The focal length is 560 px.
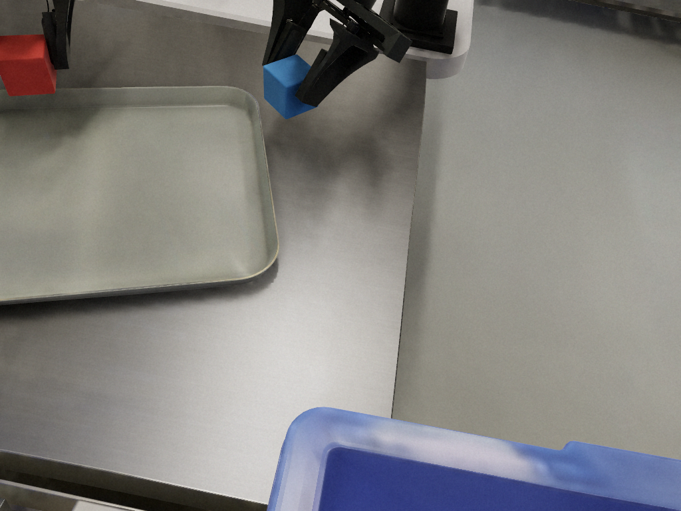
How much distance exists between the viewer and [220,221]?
1.570 feet

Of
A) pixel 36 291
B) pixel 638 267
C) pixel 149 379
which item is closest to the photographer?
pixel 149 379

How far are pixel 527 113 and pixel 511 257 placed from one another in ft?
2.394

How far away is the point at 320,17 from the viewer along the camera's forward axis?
802 millimetres

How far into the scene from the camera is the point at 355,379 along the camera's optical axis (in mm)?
399

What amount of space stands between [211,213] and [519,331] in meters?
1.107

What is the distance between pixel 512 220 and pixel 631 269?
354 millimetres

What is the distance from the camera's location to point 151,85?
59.9cm

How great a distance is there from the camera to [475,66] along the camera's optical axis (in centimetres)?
220.9

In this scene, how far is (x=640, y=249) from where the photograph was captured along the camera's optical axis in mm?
1642

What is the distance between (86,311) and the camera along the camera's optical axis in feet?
1.352

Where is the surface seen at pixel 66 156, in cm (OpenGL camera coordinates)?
(-25.1, 9.0, -51.1)

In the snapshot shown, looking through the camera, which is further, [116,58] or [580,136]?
[580,136]

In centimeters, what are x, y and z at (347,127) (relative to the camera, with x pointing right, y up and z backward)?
(0.7, 13.4, -58.6)

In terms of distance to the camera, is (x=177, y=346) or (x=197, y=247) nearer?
(x=177, y=346)

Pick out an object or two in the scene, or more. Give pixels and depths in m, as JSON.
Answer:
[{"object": "red block", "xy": [22, 60], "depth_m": 0.460}, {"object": "blue block", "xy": [275, 79], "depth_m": 0.485}]

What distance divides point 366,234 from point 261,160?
0.122 metres

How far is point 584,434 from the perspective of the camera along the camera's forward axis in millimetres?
1245
